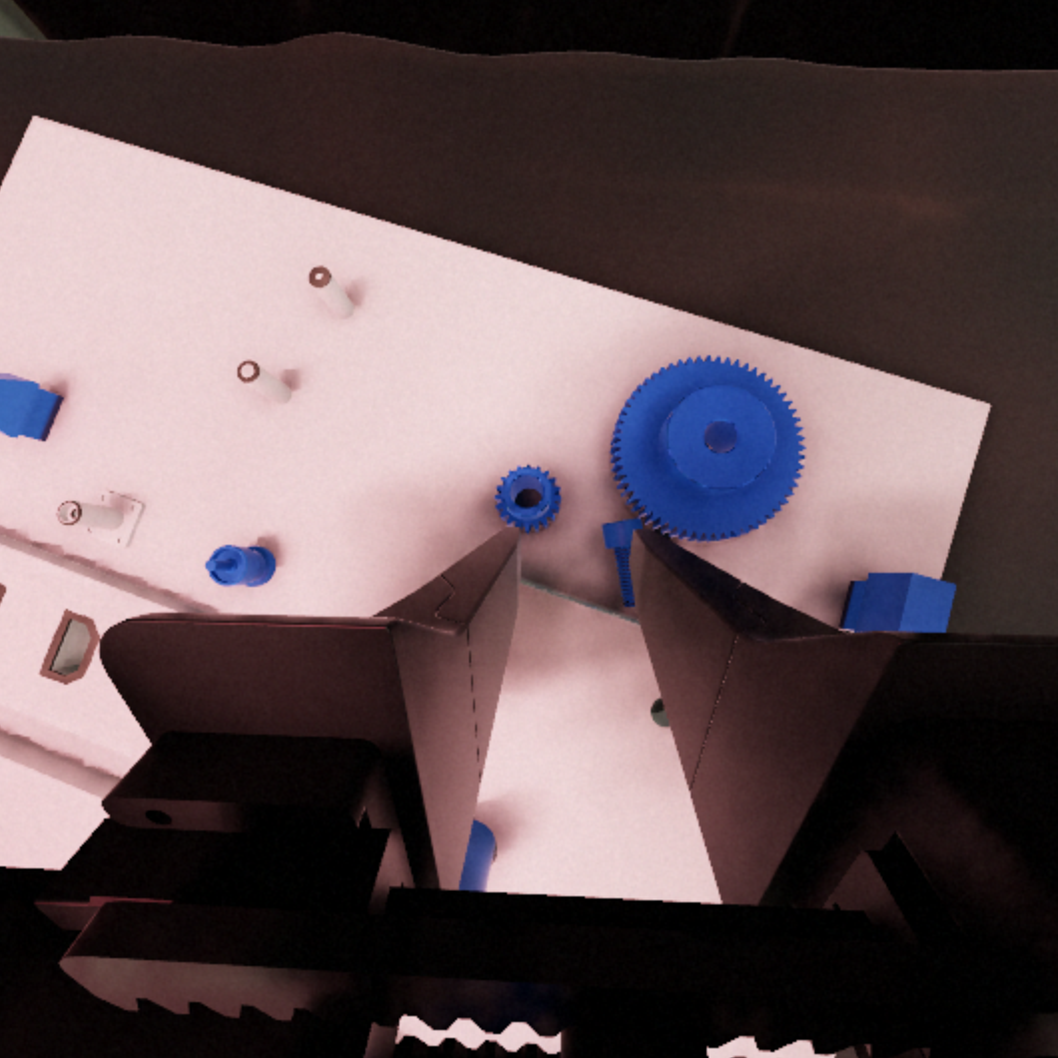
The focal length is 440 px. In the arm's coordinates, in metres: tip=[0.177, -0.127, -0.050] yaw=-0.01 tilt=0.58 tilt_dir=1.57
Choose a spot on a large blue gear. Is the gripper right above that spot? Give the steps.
Large blue gear: pixel (747, 464)
Going straight down, the gripper lands at: (567, 555)
Offset right in the image ≈ 0.053 m
Offset up in the image ≈ 0.029 m
Image right, in the arm's axes = (cos(yaw), sin(yaw)) = (cos(-0.01), sin(-0.01)) = (1.000, -0.010)
Image up, in the arm's axes = (-sin(yaw), cos(yaw)) = (0.010, 1.000)
Move = offset right × image right + offset up × image up = 0.053 × (1.000, -0.010) + 0.029 × (0.010, 1.000) = (0.053, 0.028) m
New position = tip + move = (0.177, -0.127) + (0.053, 0.028) = (0.230, -0.099) m
Distance to move = √(0.053² + 0.028²) = 0.060 m
Lined up (within 0.02 m)? 0.060 ≥ 0.02, so no
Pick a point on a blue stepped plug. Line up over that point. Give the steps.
Blue stepped plug: pixel (252, 557)
Going straight down, the gripper lands at: (567, 555)
Offset right in the image ≈ -0.106 m
Offset up in the image ≈ -0.004 m
Image right, in the arm's axes = (cos(yaw), sin(yaw)) = (cos(-0.01), sin(-0.01)) = (1.000, -0.010)
Image up, in the arm's axes = (-sin(yaw), cos(yaw)) = (0.010, 1.000)
Move = offset right × image right + offset up × image up = -0.106 × (1.000, -0.010) + (-0.004) × (0.010, 1.000) = (-0.106, -0.003) m
New position = tip + move = (0.177, -0.127) + (-0.106, -0.003) = (0.071, -0.130) m
Distance to move = √((-0.106)² + (-0.003)²) = 0.106 m
Lined up before the move (within 0.02 m)? 0.106 ≥ 0.02, so no
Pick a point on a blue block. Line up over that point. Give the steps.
Blue block: pixel (10, 400)
Going straight down, the gripper lands at: (567, 555)
Offset right in the image ≈ -0.193 m
Offset up in the image ≈ 0.048 m
Image right, in the arm's axes = (cos(yaw), sin(yaw)) = (cos(-0.01), sin(-0.01)) = (1.000, -0.010)
Image up, in the arm's axes = (-sin(yaw), cos(yaw)) = (0.010, 1.000)
Move = offset right × image right + offset up × image up = -0.193 × (1.000, -0.010) + 0.048 × (0.010, 1.000) = (-0.193, 0.050) m
New position = tip + move = (0.177, -0.127) + (-0.193, 0.050) = (-0.016, -0.077) m
Distance to move = √((-0.193)² + 0.050²) = 0.199 m
Lined up before the move (within 0.02 m)? 0.199 ≥ 0.02, so no
